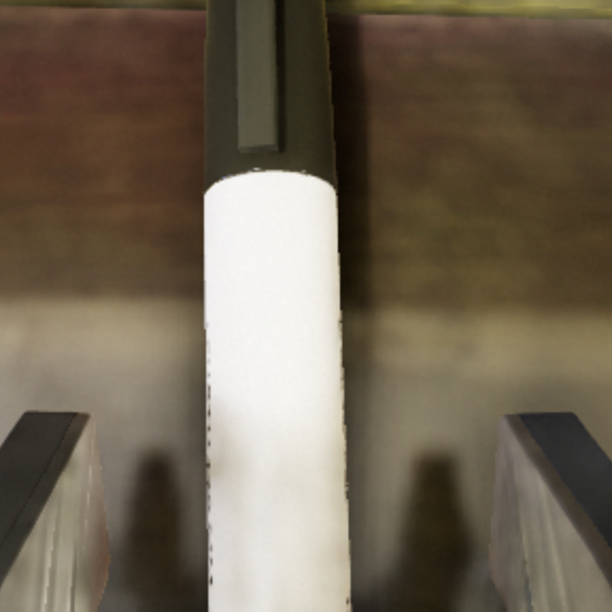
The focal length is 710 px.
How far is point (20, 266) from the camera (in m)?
0.108
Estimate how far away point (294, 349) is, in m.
0.085
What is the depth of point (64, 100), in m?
0.115
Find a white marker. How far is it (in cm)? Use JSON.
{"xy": [287, 570], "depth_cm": 8.0}
